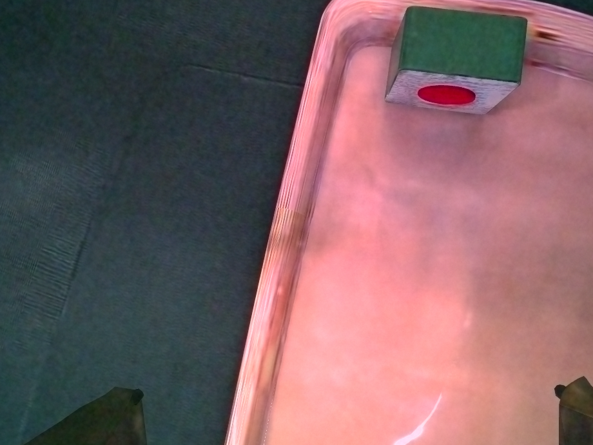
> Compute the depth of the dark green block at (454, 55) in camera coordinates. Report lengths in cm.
17.1
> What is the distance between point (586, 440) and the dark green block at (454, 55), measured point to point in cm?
12.6
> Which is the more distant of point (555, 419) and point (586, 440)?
point (555, 419)
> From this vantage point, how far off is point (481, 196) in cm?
20.8
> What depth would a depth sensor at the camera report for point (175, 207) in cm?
21.3
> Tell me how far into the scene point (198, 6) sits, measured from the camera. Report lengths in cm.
21.5
